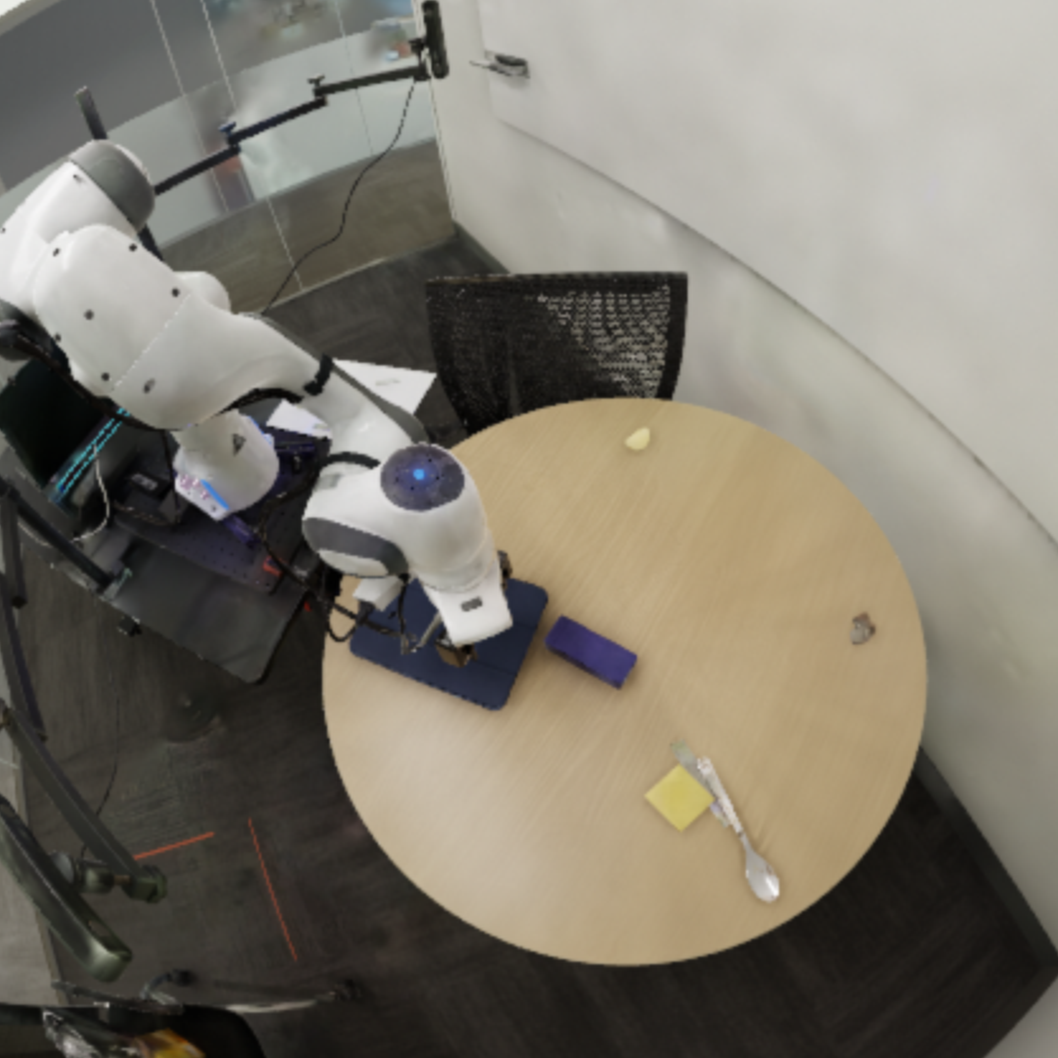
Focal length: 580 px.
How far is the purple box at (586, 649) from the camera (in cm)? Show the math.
Real span ≈ 12.3 cm
Endpoints: (550, 629), (629, 673)
Span in pixels = √((629 − 550)² + (673 − 629)²) = 90 px
Distance from the camera = focal length × real span / span in pixels = 580 × 12.3 / 90 = 79.3 cm
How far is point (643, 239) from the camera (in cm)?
144.8
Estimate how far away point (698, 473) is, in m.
0.958
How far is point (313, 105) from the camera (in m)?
1.002
